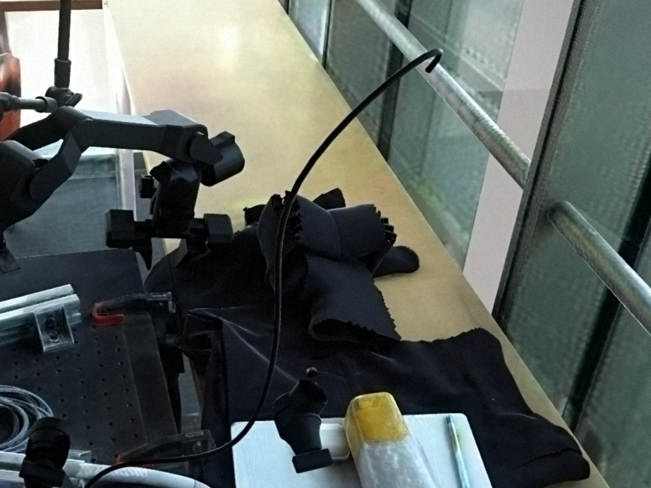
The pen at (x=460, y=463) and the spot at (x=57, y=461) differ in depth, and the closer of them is the spot at (x=57, y=461).
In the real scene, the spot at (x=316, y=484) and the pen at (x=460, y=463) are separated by 6.9 inches, point to point.
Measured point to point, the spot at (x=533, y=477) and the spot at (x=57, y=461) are 23.0 inches apart.
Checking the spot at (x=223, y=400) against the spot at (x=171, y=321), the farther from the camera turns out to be the spot at (x=171, y=321).
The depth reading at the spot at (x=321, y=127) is 71.3 inches.
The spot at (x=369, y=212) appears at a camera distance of 53.3 inches.
